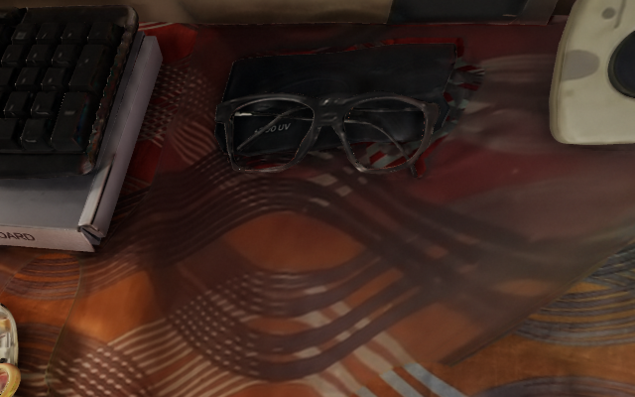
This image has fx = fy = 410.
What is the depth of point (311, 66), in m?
0.29
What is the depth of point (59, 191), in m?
0.26
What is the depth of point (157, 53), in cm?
31.2
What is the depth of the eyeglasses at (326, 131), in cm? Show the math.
Actual size ≈ 13.4 cm
Opposite edges: (225, 130), (431, 134)
Size in the image = √((431 − 225)² + (134 − 130)²) = 206 px
Depth = focal length × actual size ÷ size in the image = 410 × 13.4 ÷ 206 = 26.7 cm
